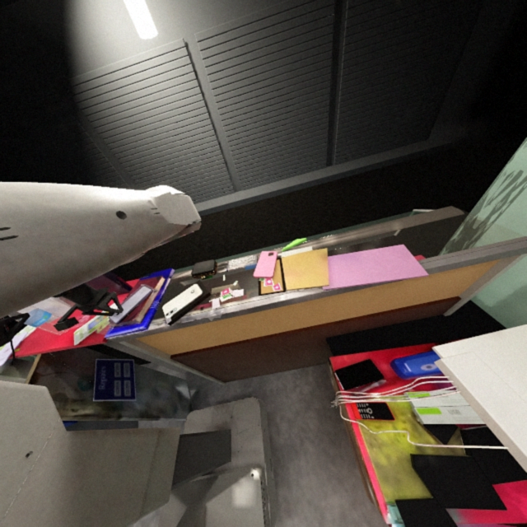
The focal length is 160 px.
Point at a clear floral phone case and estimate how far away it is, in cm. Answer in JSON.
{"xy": [240, 261], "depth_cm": 70.2}
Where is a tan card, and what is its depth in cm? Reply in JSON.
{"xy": [309, 263], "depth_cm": 60.3}
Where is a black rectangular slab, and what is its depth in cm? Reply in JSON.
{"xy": [382, 412], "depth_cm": 58.0}
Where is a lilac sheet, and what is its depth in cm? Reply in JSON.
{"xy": [379, 261], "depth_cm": 54.2}
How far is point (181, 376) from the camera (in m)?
1.427
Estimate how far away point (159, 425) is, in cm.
121.6
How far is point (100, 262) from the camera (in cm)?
17.8
